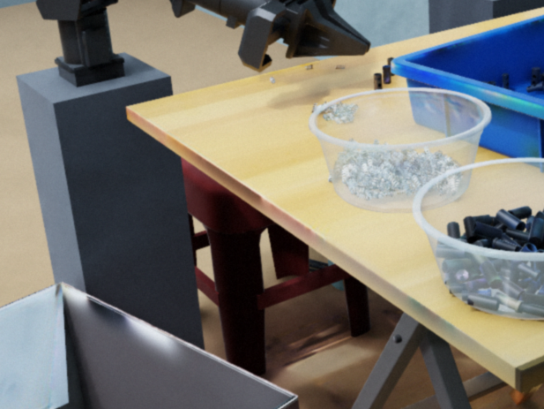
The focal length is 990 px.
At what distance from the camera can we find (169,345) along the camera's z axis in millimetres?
1037

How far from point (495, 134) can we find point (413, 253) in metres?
0.191

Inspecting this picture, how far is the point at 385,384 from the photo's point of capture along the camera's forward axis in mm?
982

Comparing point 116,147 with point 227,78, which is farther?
point 227,78

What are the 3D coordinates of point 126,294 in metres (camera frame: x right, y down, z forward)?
(-0.175, 0.108, 1.193)

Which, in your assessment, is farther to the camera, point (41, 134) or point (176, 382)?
point (41, 134)

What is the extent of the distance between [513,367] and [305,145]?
0.381 meters

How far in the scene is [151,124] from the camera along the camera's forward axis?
976 mm

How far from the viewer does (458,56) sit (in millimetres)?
927

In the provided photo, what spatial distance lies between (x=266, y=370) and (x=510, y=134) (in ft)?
2.428

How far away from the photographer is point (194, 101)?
1.030m

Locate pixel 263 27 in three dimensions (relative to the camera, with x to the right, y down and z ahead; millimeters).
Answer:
(-8, -166, 930)

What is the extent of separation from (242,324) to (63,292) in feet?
1.039

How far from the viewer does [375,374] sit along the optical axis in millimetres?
990

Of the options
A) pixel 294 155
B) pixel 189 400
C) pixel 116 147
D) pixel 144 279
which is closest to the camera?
pixel 294 155

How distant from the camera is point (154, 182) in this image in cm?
116.3

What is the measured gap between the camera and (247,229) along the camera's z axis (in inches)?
53.12

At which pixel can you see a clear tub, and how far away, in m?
(376, 162), 0.713 m
